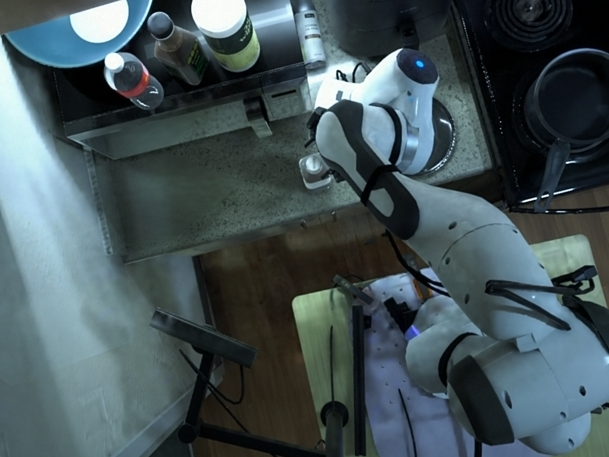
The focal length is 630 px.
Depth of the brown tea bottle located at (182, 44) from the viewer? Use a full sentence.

The distance from the camera to the brown tea bottle located at (182, 44) is 1.032 meters.

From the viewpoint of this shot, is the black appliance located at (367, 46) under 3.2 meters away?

Yes.

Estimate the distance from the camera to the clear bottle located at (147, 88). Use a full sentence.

Relative to the camera, the clear bottle located at (147, 88) sits at a depth of 1.078 meters.

